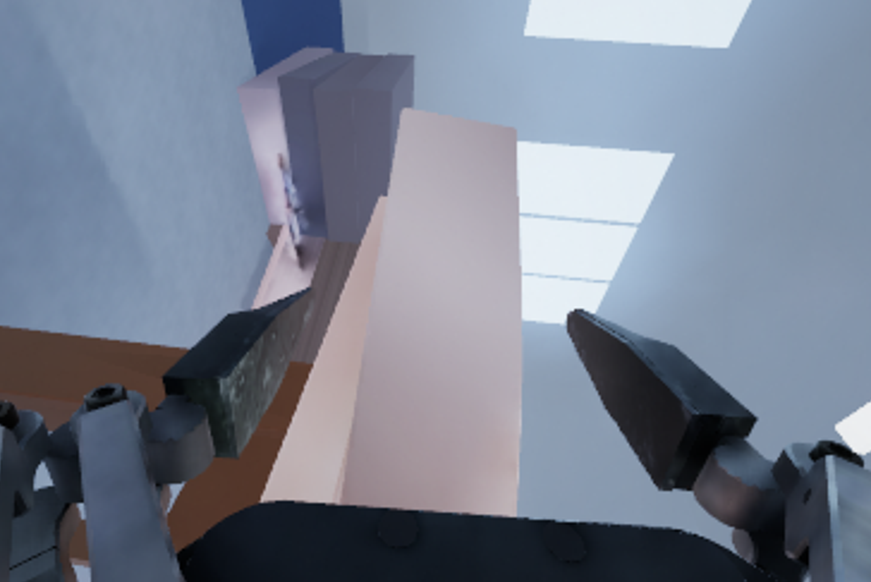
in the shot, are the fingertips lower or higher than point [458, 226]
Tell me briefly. In the shot, the fingertips appear lower than point [458, 226].
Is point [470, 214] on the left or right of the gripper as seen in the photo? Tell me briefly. Point [470, 214]? right.
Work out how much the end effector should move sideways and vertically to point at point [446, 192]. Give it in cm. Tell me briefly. Correction is 0.2 centimetres to the right and 3.5 centimetres up.
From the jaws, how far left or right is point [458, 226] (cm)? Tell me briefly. From here, 0.6 centimetres to the right.
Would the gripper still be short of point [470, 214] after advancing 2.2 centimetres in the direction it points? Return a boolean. false
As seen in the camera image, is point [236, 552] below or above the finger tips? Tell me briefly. Point [236, 552] appears below the finger tips in the camera image.
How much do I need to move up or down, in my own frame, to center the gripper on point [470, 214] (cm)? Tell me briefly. It's 2.8 centimetres up.
